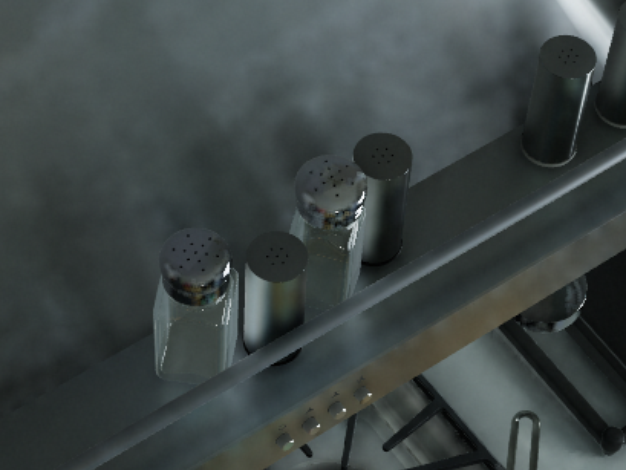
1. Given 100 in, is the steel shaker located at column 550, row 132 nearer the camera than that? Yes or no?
Yes.
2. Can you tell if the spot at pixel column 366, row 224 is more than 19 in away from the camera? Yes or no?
Yes.
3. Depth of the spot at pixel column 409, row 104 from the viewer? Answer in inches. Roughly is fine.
43 in.
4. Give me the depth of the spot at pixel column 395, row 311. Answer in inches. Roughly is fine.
42 in.
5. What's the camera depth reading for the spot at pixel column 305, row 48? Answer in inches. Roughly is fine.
41 in.
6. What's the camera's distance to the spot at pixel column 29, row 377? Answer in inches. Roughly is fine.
40 in.
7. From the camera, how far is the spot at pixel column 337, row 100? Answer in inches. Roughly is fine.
42 in.
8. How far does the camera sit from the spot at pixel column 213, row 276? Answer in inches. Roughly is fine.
38 in.
